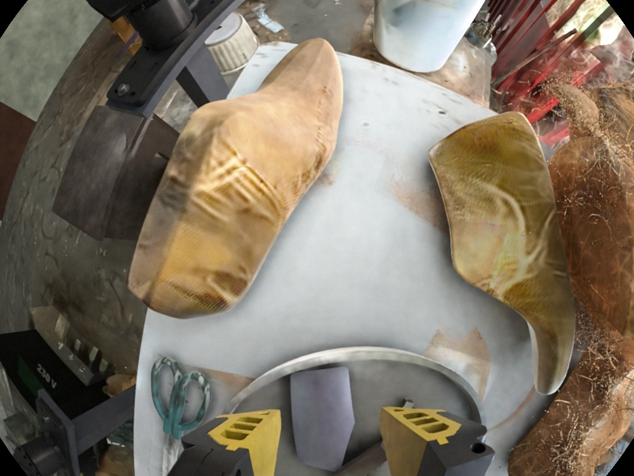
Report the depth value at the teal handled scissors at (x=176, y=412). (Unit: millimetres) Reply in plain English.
From the lens, the teal handled scissors at (x=176, y=412) is about 170 millimetres away.
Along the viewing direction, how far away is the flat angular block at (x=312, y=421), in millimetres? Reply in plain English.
The distance from the camera to the flat angular block at (x=312, y=421) is 157 millimetres.
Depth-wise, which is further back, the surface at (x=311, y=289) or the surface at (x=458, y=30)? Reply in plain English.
Comparing the surface at (x=311, y=289) with the surface at (x=458, y=30), the object at greater depth is the surface at (x=458, y=30).
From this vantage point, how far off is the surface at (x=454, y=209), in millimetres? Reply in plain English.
Measured from the camera, the surface at (x=454, y=209) is 165 millimetres away.
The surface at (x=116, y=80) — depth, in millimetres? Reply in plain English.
The surface at (x=116, y=80) sits 190 millimetres from the camera.
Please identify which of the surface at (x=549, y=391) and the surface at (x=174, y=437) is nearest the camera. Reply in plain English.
Looking at the surface at (x=549, y=391) and the surface at (x=174, y=437), the camera sits closer to the surface at (x=549, y=391).
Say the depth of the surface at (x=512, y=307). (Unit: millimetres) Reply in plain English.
The surface at (x=512, y=307) appears at a camera distance of 140 millimetres.
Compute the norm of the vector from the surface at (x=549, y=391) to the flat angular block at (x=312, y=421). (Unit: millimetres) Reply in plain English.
The surface at (x=549, y=391) and the flat angular block at (x=312, y=421) sit about 184 millimetres from each other.
